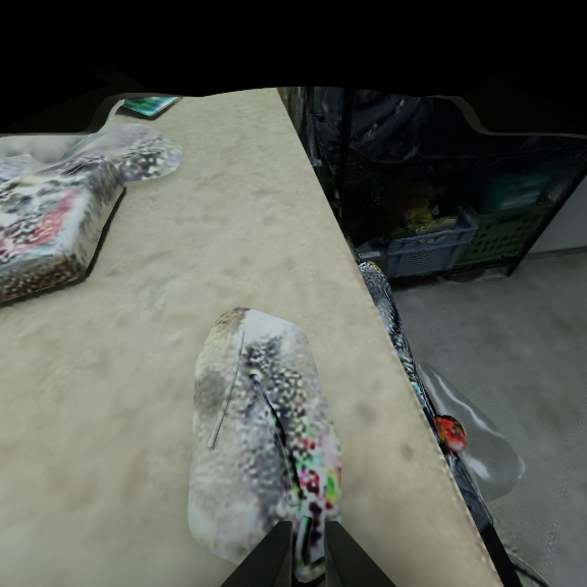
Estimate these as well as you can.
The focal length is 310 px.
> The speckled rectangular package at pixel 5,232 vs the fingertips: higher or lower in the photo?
Higher.
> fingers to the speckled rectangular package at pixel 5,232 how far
Approx. 20.8 centimetres.
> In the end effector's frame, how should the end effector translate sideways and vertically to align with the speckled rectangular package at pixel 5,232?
16.2 centimetres to the left, 11.4 centimetres up.
